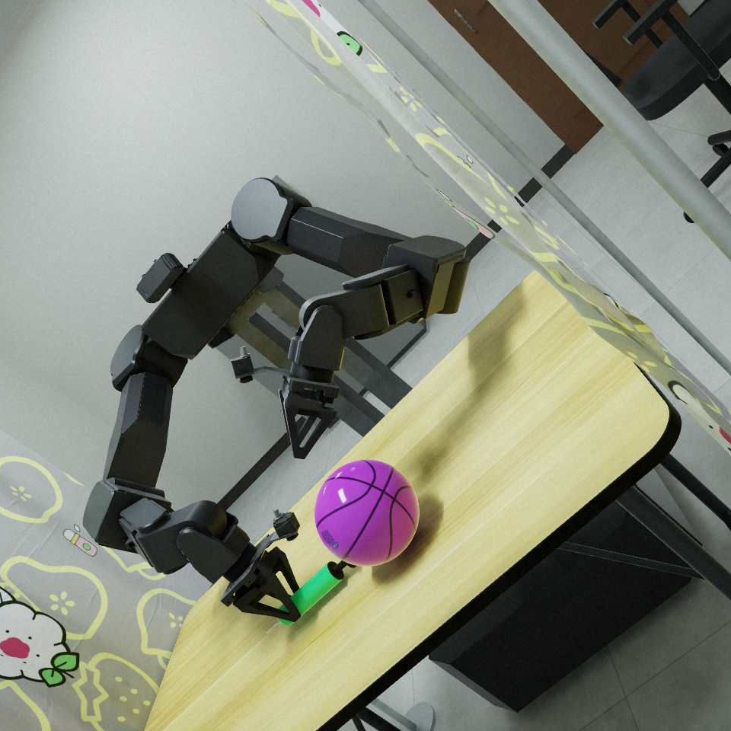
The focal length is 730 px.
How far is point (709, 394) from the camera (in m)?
1.206
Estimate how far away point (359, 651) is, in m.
0.848
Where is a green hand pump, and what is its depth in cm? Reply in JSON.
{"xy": [317, 589], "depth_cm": 99.2}
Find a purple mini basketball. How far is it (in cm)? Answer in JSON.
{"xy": [370, 512], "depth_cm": 85.9}
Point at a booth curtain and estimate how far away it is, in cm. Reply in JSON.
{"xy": [578, 288], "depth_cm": 82.6}
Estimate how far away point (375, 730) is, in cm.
204.7
